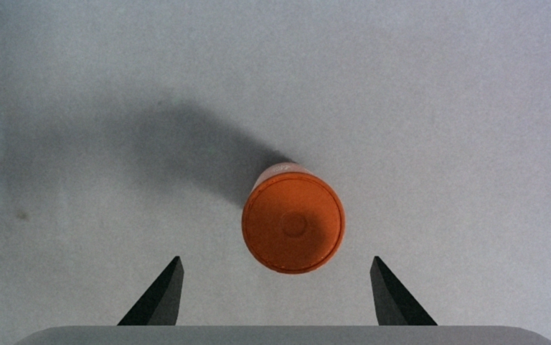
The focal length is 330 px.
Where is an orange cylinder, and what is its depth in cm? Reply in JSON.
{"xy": [312, 231], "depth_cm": 14.5}
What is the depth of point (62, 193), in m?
0.225
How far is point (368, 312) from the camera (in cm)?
23.2
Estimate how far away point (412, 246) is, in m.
0.228
